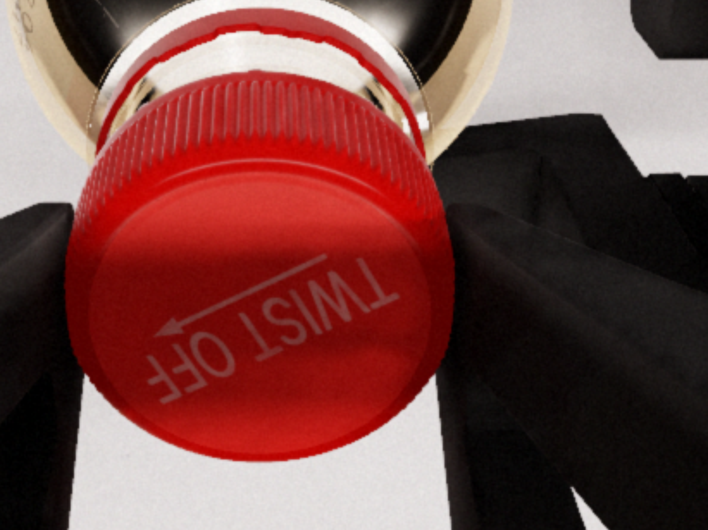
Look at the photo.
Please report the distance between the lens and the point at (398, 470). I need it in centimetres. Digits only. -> 32.3
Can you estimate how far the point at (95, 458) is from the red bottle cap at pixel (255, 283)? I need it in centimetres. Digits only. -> 24.1
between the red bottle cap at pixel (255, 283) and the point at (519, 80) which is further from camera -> point at (519, 80)
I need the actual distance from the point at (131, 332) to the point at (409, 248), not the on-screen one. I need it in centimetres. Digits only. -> 2.1
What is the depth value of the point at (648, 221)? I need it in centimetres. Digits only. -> 17.4
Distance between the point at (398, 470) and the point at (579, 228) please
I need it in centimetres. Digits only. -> 16.4
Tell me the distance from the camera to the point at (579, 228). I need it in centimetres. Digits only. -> 17.2
